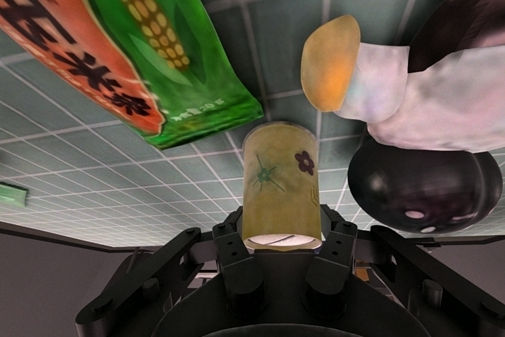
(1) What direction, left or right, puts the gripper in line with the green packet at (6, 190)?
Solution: left
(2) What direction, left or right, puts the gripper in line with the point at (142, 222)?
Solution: left
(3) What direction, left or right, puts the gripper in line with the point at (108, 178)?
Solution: left
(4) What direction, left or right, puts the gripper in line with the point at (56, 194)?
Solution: left
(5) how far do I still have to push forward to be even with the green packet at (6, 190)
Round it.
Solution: 5 centimeters
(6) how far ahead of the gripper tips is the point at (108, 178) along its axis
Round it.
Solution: 4 centimeters
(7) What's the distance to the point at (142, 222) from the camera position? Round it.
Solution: 33 centimeters
